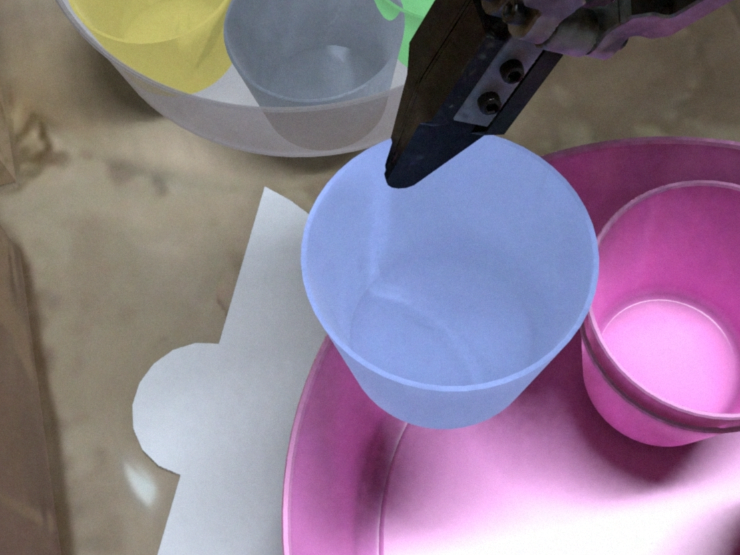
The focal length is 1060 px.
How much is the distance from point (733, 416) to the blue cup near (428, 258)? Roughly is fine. about 10 cm
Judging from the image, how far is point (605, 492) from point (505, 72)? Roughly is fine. about 21 cm
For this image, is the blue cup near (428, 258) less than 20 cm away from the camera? no
